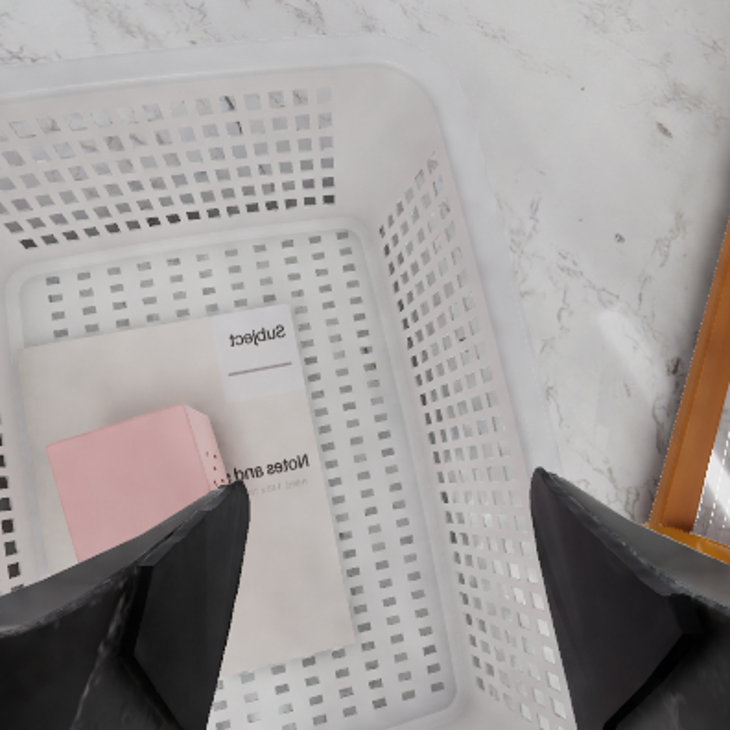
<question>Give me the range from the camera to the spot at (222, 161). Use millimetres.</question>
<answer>Somewhere near 290 mm.</answer>
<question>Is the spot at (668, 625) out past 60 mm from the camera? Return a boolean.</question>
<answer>true</answer>
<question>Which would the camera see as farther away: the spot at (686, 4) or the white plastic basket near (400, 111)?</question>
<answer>The spot at (686, 4).</answer>
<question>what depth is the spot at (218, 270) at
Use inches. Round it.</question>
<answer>13 in.</answer>
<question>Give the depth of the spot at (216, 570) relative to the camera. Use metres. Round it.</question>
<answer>It's 0.12 m away.</answer>
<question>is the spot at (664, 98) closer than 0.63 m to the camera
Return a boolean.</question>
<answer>true</answer>
